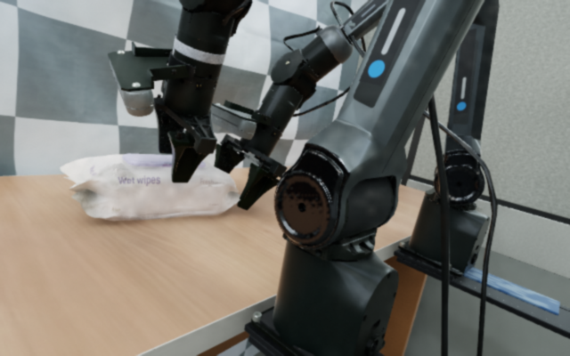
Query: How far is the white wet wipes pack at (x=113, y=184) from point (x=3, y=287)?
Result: About 16.7 cm.
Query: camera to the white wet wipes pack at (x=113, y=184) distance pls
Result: About 43.2 cm.
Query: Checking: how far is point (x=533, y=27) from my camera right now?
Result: About 82.6 cm.
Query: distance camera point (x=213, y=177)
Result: About 50.8 cm.
